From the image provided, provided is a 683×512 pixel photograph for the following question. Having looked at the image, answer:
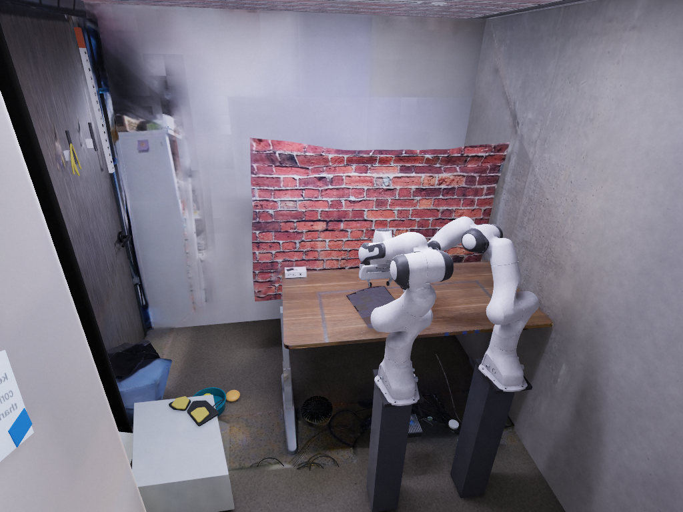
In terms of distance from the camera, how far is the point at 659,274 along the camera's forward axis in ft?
5.090

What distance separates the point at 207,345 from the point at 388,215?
1.879m

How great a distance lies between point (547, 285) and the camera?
2212mm

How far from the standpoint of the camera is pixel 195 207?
3.036 meters

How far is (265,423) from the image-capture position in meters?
2.569

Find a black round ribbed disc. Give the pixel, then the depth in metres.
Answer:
(315, 413), 2.569 metres

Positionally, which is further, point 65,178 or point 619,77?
point 65,178

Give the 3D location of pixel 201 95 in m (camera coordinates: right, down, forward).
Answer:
(-0.976, -1.119, 2.720)

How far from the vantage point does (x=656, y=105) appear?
5.078 feet

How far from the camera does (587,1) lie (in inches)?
73.77

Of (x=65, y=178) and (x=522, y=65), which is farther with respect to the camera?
(x=522, y=65)

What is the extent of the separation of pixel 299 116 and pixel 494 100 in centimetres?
138.5

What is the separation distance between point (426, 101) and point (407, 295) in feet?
7.097

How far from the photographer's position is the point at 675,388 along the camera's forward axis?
1.496m

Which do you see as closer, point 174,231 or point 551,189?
point 551,189

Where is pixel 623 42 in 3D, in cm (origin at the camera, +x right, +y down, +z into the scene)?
(121.6, -92.3, 169.0)

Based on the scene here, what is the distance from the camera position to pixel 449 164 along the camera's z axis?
246.0 cm

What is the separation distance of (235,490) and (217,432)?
0.341 metres
